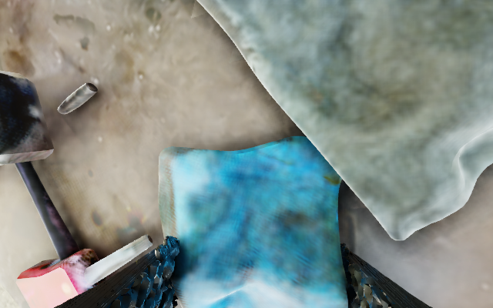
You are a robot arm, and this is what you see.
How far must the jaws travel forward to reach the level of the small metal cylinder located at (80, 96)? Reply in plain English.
The axial distance from the jaws to the small metal cylinder located at (80, 96) is 0.041 meters.
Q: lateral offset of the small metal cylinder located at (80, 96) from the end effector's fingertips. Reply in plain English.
The off-center distance of the small metal cylinder located at (80, 96) from the gripper centerline is 0.083 meters left.
